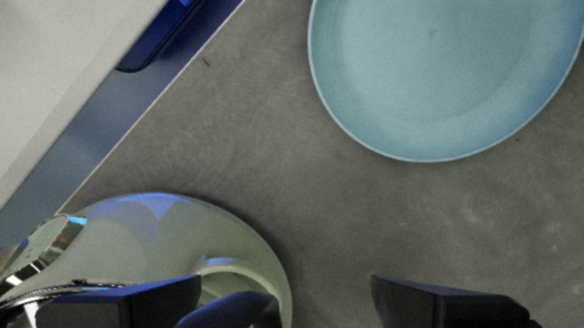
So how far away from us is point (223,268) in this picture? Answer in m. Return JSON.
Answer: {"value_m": 0.259}
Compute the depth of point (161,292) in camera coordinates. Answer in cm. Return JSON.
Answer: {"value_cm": 15.6}
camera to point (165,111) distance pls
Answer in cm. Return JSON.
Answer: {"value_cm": 34.2}
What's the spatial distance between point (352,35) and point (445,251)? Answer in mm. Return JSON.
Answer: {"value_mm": 236}
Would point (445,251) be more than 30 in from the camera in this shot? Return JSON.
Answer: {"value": false}
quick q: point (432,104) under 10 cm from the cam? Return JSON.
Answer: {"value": false}
